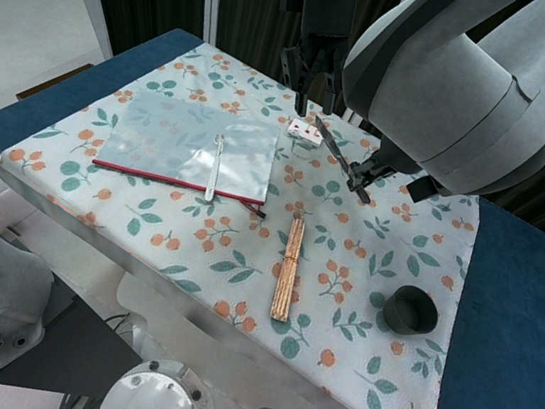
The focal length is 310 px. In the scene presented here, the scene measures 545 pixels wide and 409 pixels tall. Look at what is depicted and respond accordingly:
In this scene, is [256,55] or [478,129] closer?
[478,129]

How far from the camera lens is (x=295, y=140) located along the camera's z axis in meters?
0.74

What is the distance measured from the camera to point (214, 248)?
545 mm

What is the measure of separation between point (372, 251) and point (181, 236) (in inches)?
14.29

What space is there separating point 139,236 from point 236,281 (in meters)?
0.18

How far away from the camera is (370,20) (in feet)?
2.72

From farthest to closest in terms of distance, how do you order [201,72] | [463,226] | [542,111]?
[201,72] → [463,226] → [542,111]

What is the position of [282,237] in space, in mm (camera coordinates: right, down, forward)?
(18, 62, 584)

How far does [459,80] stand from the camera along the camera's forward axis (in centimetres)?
22.8

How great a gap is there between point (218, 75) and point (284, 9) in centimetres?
37.0

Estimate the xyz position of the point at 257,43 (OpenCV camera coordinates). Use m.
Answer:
(-0.050, -0.529, 1.020)

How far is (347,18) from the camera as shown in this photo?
1.416ft

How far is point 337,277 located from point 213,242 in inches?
9.10

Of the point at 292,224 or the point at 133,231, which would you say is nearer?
the point at 133,231

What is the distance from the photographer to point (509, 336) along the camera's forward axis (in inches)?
22.37

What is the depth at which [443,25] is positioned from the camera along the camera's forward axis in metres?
0.18

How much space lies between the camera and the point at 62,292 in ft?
1.45

